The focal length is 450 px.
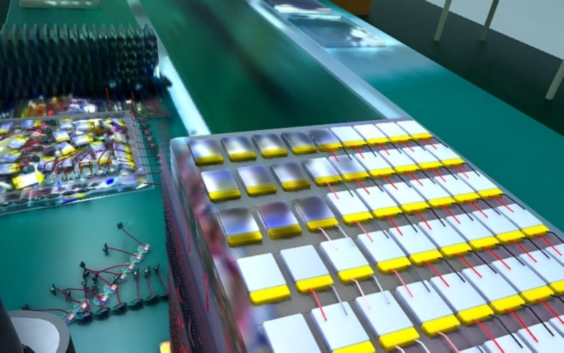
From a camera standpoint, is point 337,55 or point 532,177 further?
point 337,55

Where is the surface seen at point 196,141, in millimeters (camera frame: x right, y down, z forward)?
(-62, -25, 325)

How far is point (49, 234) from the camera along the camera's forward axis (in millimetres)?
586

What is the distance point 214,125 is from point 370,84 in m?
0.477

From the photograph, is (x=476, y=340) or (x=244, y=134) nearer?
(x=476, y=340)

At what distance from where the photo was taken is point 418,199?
29.8 cm

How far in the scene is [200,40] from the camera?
1.323 meters

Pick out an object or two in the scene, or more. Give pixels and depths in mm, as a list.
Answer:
- packed battery (237, 144): 329 mm

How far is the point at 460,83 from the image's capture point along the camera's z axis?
126.2 centimetres

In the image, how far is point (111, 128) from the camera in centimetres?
77.4

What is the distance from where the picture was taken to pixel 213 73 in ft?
3.683

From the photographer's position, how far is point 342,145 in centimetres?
35.4

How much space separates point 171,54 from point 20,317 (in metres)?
1.103

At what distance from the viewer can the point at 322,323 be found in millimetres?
206

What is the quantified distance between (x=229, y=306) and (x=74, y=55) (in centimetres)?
81.4

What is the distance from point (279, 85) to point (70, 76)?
1.545ft

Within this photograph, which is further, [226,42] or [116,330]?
[226,42]

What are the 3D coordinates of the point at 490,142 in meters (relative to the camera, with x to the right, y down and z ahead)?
(0.453, -0.074, 0.974)
